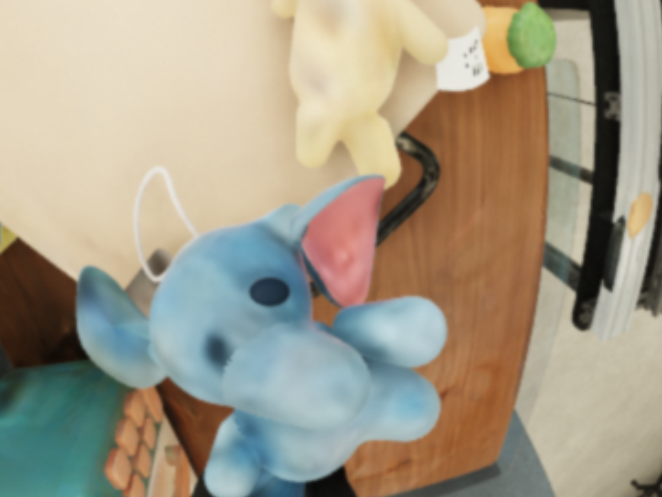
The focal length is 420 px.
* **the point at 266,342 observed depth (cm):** 6.8
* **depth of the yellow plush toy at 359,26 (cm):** 8.0
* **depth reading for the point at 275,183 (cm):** 11.7
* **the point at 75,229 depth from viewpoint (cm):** 10.9
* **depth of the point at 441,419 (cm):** 32.4
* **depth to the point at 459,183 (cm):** 24.1
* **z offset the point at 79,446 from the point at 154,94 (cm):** 5.4
